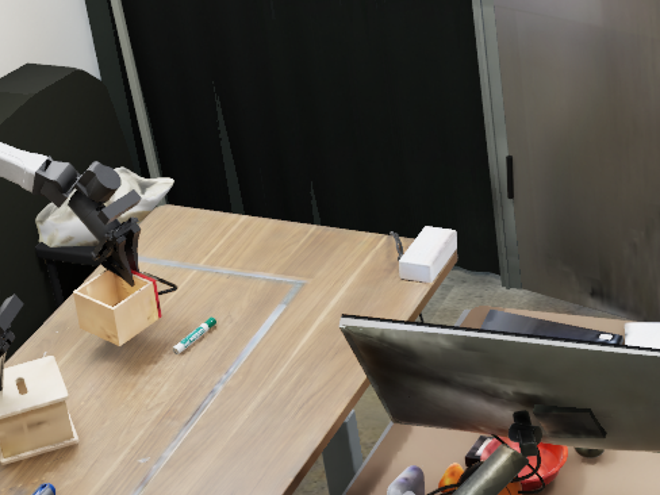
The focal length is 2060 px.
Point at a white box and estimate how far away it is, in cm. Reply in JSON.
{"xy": [426, 249], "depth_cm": 421.8}
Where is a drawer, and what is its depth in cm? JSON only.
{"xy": [106, 314], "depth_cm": 400.8}
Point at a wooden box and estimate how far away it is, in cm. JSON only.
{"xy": [22, 399], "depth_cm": 380.3}
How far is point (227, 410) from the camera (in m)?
3.89
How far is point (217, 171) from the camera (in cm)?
598.7
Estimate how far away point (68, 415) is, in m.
3.83
